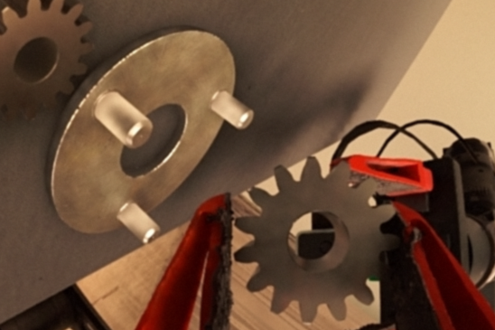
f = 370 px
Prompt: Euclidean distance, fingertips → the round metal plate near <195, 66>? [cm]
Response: About 12.4 cm.

